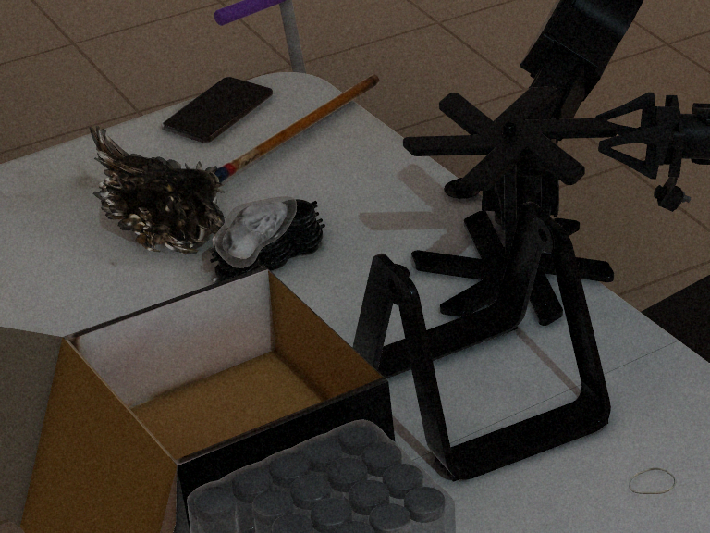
Q: Work out whether the feather duster at pixel (131,191) or the surface at (108,487) is the more distant one.
A: Looks like the feather duster at pixel (131,191).
Q: Check whether the distance from the camera to the purple scooter at pixel (295,58) is below 17 ft. Answer yes or no.
A: Yes
Q: So how far away from us is the black flat slab at pixel (230,99) in this picture?
A: It's roughly 10.1 ft from the lens.
